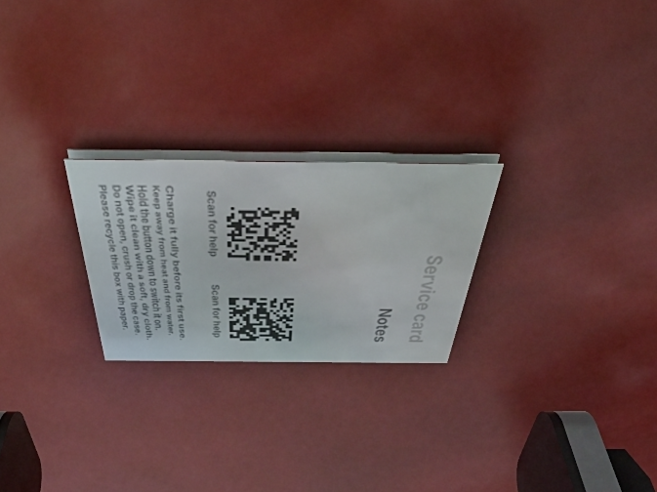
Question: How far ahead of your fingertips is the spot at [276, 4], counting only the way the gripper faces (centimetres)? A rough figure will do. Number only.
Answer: 3

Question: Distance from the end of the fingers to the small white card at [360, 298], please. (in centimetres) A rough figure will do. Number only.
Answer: 3

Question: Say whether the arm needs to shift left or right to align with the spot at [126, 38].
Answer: left

